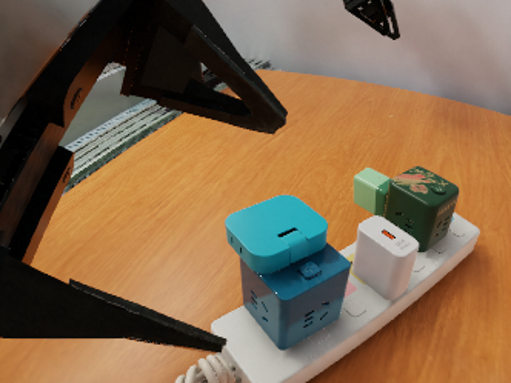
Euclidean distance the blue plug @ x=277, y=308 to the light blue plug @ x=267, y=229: 55 mm
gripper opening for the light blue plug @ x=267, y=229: 67 mm
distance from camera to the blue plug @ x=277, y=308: 242 mm
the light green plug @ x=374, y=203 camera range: 362 mm
